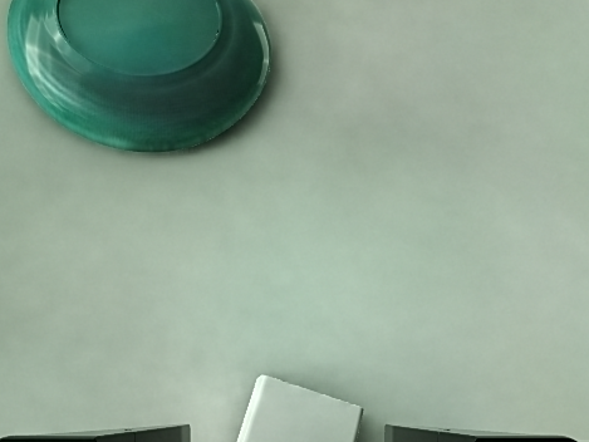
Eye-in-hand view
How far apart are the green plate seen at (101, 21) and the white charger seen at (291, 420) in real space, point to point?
Roughly 10.7 inches.
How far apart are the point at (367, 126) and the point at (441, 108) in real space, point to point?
Roughly 2.6 inches.
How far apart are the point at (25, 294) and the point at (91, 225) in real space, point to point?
Roughly 2.1 inches.
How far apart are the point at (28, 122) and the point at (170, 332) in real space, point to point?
Roughly 6.4 inches.
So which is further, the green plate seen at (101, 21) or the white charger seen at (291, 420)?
The green plate.
